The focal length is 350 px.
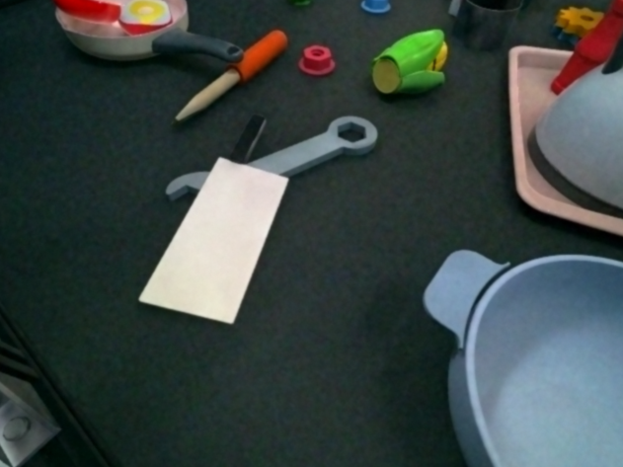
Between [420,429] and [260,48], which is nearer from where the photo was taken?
[420,429]

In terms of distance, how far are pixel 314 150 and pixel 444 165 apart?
98mm

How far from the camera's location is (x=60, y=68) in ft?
1.043

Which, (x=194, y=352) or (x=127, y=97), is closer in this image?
(x=194, y=352)

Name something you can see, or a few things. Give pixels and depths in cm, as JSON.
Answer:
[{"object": "white toy cleaver", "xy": [215, 277], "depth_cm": 19.5}, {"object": "grey wrench", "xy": [274, 164], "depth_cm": 24.6}, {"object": "pink tray", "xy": [532, 64], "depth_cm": 34.3}, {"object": "toy vegetable", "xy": [427, 50], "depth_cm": 28.2}]

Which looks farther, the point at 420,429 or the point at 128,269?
the point at 128,269

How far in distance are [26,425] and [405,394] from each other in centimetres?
16.1

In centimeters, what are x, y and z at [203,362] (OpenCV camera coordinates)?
(-5.5, 6.5, 17.4)

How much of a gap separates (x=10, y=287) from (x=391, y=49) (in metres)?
0.311

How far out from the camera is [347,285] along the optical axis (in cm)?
20.3

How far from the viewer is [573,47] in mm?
375

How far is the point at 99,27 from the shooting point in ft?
1.150

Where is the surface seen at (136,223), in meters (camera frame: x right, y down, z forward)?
(-0.113, -0.006, 0.221)

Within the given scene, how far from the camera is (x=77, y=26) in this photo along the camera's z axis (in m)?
0.335

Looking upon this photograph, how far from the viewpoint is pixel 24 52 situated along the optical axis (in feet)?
1.086

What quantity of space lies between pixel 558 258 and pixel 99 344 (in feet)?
0.728

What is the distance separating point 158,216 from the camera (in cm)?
22.5

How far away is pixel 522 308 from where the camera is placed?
0.178 meters
